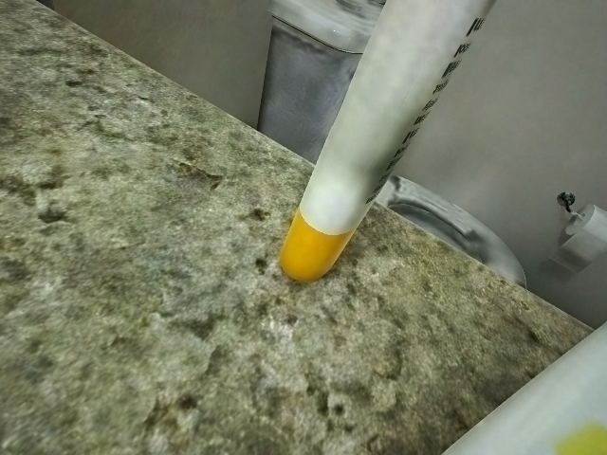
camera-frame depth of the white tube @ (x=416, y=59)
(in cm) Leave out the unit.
8.9

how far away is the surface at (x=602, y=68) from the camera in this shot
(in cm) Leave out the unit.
101.9

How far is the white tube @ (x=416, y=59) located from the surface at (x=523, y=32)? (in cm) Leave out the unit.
123.6

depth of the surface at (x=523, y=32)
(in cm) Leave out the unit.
105.3

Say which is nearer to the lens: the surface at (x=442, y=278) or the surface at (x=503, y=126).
surface at (x=442, y=278)

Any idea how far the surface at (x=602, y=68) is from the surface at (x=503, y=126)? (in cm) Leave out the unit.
27.2

